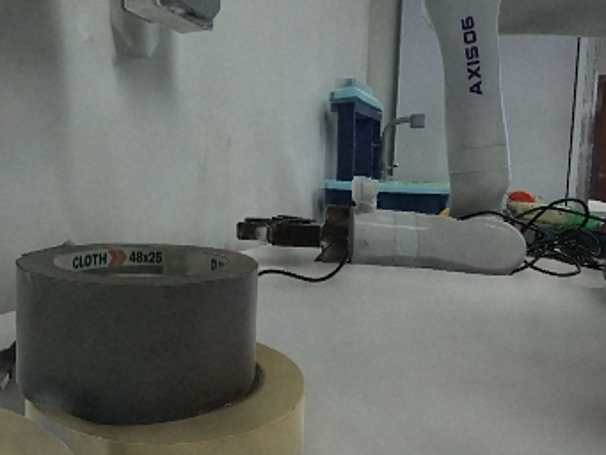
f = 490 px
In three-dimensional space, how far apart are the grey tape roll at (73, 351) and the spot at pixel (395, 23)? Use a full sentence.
The estimated distance from the spot at pixel (395, 23) to the grey tape roll at (73, 351) is 1559 millimeters.
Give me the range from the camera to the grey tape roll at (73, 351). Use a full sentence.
The z-distance from the camera to the grey tape roll at (73, 351) is 161 millimeters.
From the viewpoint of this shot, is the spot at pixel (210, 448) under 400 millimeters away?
Yep
